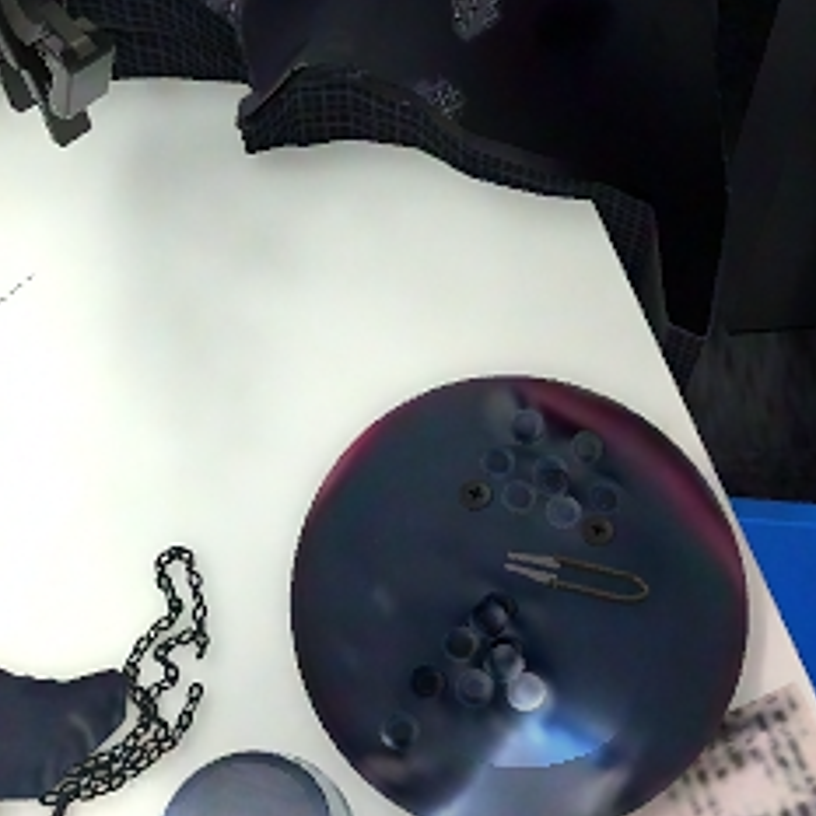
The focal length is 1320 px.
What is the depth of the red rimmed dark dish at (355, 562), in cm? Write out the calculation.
Real span ≈ 23.5 cm
Edge pixels: (290, 607), (749, 607)
Span in the image = 749 − 290 = 459 px
Depth = focal length × real span / span in the image = 1320 × 23.5 / 459 = 67.6 cm
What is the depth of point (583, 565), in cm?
69.7
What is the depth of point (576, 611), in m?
0.691
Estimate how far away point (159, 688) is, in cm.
64.4
